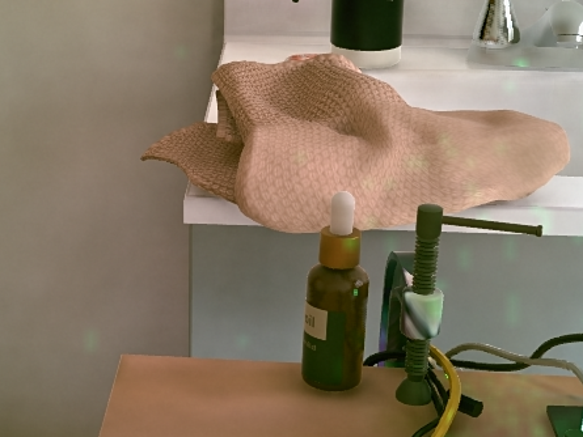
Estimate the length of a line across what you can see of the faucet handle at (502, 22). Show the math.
Actual size: about 3.6 cm
Edges: (477, 22), (517, 22)
Size in the image = 517 - 477 = 40 px
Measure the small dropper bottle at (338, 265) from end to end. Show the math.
Actual size: about 11.5 cm
Edges: (329, 391), (344, 191)
Size in the image = sqrt((344 - 329)^2 + (391 - 191)^2) = 201 px
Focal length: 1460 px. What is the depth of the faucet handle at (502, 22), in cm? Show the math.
Distance from the camera = focal length * actual size / size in the image = 1460 * 3.6 / 40 = 131.4 cm
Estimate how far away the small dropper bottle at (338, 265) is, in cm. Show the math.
Distance from the camera = focal length * actual size / size in the image = 1460 * 11.5 / 201 = 83.5 cm
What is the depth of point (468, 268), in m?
1.001
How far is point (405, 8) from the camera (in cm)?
138.3
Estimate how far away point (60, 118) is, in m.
1.464
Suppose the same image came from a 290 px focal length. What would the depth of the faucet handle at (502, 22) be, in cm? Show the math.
Distance from the camera = focal length * actual size / size in the image = 290 * 3.6 / 40 = 26.1 cm
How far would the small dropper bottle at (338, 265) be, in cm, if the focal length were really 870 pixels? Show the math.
Distance from the camera = focal length * actual size / size in the image = 870 * 11.5 / 201 = 49.8 cm
